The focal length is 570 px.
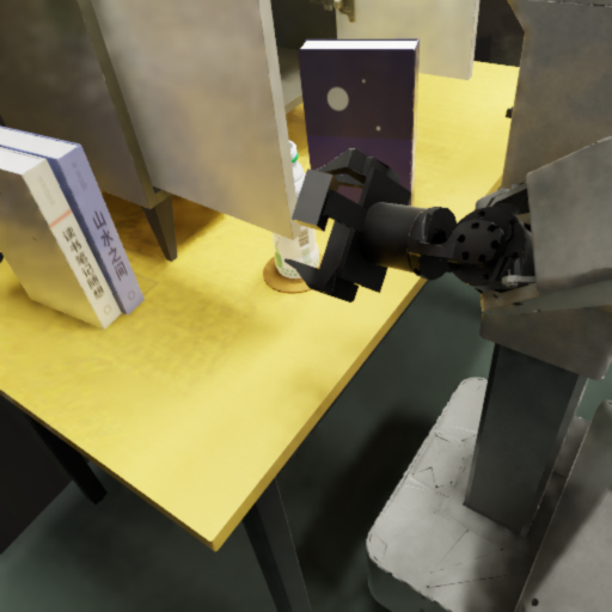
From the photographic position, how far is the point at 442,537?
1.049m

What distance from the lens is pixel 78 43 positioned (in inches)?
25.90

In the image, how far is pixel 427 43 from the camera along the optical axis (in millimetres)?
953

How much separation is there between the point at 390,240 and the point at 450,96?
872mm

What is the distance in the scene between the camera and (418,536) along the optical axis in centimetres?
105.4

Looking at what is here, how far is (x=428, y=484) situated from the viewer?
112.8 centimetres

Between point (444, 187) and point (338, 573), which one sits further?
point (338, 573)

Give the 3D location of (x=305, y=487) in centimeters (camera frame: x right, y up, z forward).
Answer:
(-0.2, -45.4, 141.6)

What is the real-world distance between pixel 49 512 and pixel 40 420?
2.912ft

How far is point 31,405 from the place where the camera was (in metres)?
0.712

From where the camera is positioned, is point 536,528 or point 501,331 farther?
point 536,528

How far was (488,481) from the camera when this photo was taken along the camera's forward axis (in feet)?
3.245

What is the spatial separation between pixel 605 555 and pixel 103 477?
118.5 cm

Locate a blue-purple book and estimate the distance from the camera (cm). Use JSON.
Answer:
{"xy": [85, 196], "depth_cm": 69.1}

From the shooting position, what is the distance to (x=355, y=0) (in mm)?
977

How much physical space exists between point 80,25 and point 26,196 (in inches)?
7.93

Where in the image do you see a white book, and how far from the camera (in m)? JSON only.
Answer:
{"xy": [42, 236], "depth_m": 0.698}

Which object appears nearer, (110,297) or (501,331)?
(501,331)

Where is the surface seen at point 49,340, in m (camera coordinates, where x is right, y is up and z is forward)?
(-0.361, -0.048, 0.796)
